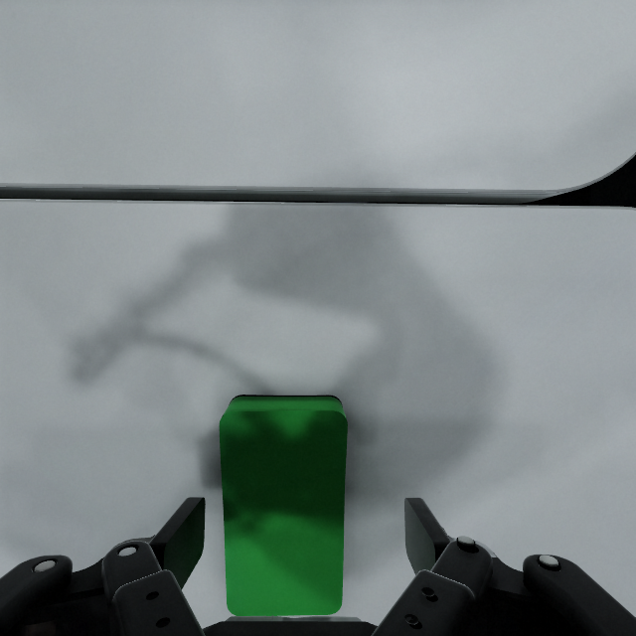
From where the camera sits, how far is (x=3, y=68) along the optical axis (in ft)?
0.455

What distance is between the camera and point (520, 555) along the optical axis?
0.610ft

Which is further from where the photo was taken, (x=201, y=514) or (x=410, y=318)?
(x=410, y=318)

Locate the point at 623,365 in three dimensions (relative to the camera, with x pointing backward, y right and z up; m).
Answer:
(-0.170, 0.149, -0.023)

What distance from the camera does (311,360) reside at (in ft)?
0.543

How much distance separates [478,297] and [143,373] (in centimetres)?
16.1

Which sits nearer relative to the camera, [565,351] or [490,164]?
[490,164]

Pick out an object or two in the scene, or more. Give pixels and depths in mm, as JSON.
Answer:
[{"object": "green block", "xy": [286, 466], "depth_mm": 152}]

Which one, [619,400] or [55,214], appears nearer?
[55,214]

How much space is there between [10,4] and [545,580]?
25.9 cm

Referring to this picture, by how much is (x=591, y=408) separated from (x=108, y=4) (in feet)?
0.907

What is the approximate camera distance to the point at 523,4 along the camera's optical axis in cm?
13.7

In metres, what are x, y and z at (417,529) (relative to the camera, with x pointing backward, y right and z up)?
(-0.121, 0.035, -0.073)

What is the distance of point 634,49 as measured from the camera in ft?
0.458

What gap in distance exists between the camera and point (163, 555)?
10.3 cm

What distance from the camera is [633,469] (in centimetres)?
17.9

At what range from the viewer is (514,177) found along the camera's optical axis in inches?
5.80

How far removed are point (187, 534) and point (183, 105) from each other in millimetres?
163
